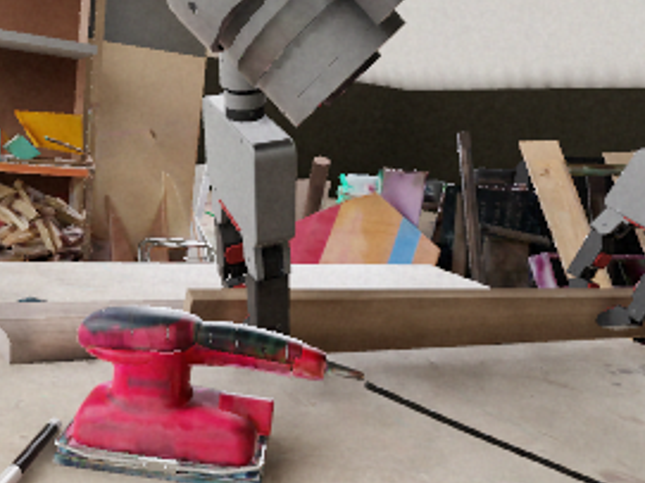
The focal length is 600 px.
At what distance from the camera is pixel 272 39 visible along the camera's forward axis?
269mm

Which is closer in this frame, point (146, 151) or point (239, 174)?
point (239, 174)

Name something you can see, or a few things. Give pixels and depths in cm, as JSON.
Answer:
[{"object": "red sander", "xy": [132, 429], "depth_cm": 52.5}]

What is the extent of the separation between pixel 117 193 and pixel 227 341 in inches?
84.81

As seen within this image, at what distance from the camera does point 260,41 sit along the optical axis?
0.27 m

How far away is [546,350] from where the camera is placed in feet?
3.57

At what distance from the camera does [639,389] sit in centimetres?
96.6

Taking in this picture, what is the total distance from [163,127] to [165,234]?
47.8 centimetres

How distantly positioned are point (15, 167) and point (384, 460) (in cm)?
177.7

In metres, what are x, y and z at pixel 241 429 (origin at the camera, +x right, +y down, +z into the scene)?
(-0.074, 0.169, 0.538)

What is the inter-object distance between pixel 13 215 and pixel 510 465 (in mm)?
1848

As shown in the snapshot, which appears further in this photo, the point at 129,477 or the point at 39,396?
the point at 39,396

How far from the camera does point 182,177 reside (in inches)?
104.46

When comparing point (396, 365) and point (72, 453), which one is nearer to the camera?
point (72, 453)

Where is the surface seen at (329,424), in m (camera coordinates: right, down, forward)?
(0.006, 0.208, 0.689)

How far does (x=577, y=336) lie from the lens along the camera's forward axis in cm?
110.2

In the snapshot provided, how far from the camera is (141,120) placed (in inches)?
98.52

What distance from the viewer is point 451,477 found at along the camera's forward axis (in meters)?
0.62
